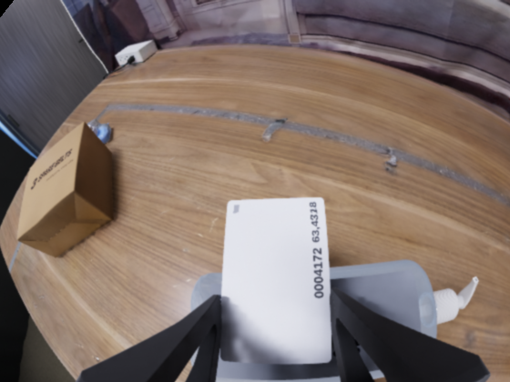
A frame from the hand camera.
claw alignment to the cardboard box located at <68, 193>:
left: 24.3 centimeters and up: 3.0 centimeters
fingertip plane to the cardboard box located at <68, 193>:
11.7 centimeters
